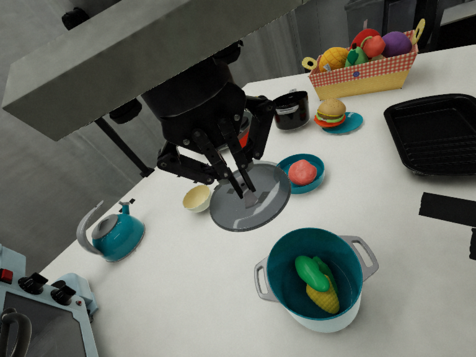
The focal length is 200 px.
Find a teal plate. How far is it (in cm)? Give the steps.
Position in the image: (347, 126)
Endpoints: (331, 133), (359, 114)
Size in the image = √((359 − 331)² + (133 − 114)²) = 34 px
True size ≈ 9.7 cm
Depth = focal length × true size ÷ size in the image = 200 × 9.7 ÷ 34 = 57.1 cm
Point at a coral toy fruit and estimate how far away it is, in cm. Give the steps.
Position in the image: (374, 49)
Endpoints: (367, 36), (379, 54)
Size in the image = √((379 − 367)² + (54 − 36)²) = 22 px
True size ≈ 5.7 cm
Depth = focal length × true size ÷ size in the image = 200 × 5.7 ÷ 22 = 51.8 cm
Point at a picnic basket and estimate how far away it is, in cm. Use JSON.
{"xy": [342, 79], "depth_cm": 60.4}
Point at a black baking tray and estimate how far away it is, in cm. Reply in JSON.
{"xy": [416, 134], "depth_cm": 43.4}
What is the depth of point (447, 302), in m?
0.241
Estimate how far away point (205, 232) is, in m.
0.467
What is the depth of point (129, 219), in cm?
52.8
